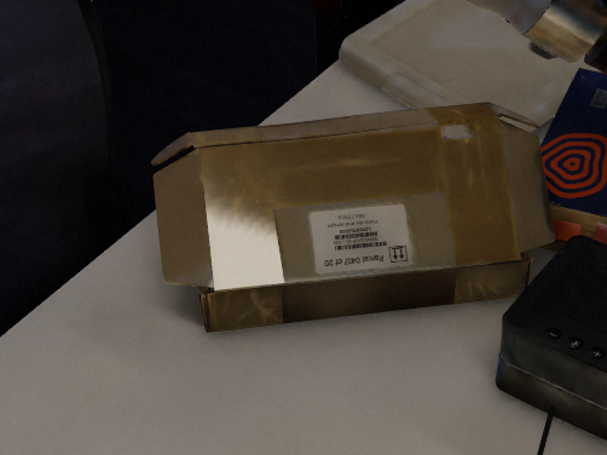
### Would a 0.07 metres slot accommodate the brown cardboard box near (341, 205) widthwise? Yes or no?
no

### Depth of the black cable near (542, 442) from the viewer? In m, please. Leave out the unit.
1.45

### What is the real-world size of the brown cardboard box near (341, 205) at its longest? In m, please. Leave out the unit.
0.31

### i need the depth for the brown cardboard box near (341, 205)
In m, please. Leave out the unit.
1.54

